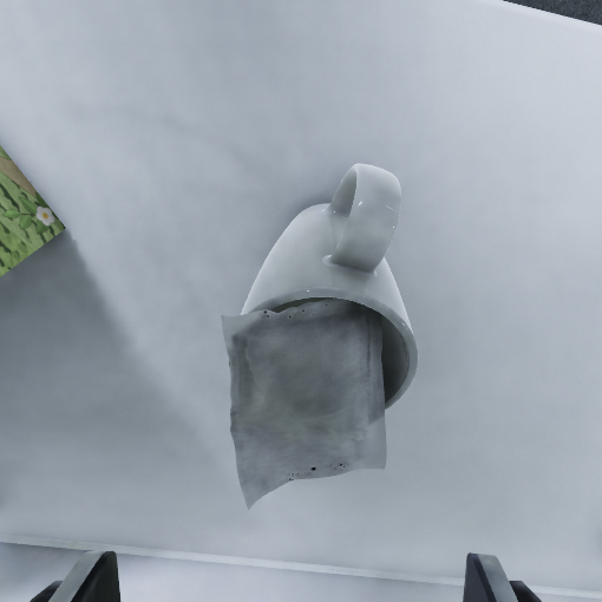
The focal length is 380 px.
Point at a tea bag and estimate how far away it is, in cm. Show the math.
Position in the image: (286, 390)
Endpoints: (230, 409), (384, 396)
Apparent size = sqrt((384 - 230)^2 + (409 - 396)^2) = 155 px
Actual size: about 5.9 cm
Depth = focal length * actual size / apparent size = 380 * 5.9 / 155 = 14.5 cm
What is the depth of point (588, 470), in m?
0.354
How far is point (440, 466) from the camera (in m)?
0.352
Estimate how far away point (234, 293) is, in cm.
25.3
